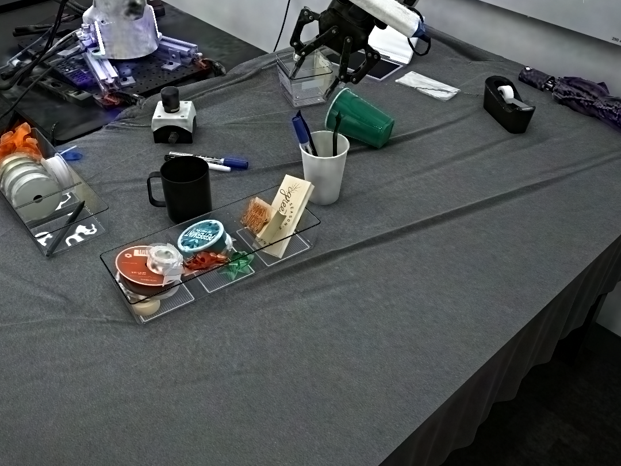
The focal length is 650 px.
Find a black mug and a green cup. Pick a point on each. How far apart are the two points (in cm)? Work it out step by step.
Black mug: pixel (184, 194), depth ≈ 107.4 cm
Green cup: pixel (354, 109), depth ≈ 130.9 cm
Gap across the image ≈ 34.9 cm
Depth gap = 130.9 − 107.4 = 23.5 cm
Total distance = √(gap across the image² + depth gap²) = √(34.9² + 23.5²) = 42.1 cm
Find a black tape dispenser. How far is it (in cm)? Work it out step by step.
Pixel: (513, 114)
Edges: (493, 117), (518, 93)
Apparent size = √((518 − 493)² + (117 − 93)²) = 35 px
True size ≈ 7.3 cm
Depth = focal length × true size / apparent size = 650 × 7.3 / 35 = 135.6 cm
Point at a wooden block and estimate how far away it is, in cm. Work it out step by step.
Pixel: (261, 215)
Edges: (253, 232), (270, 205)
Apparent size = √((270 − 253)² + (232 − 205)²) = 32 px
True size ≈ 5.1 cm
Depth = focal length × true size / apparent size = 650 × 5.1 / 32 = 103.6 cm
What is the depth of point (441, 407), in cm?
86.7
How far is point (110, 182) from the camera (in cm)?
123.0
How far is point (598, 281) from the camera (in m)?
1.220
